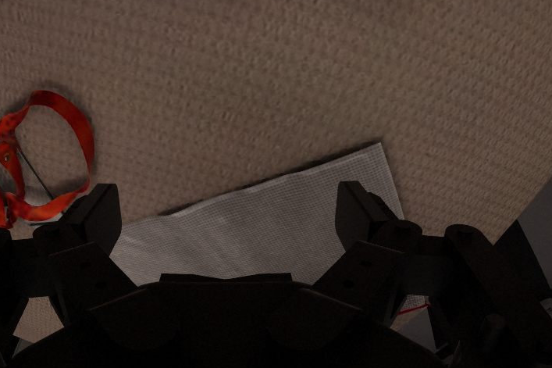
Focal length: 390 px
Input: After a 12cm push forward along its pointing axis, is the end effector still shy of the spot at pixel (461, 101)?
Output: no
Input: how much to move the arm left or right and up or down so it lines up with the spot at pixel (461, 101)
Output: right 15.8cm and up 2.7cm
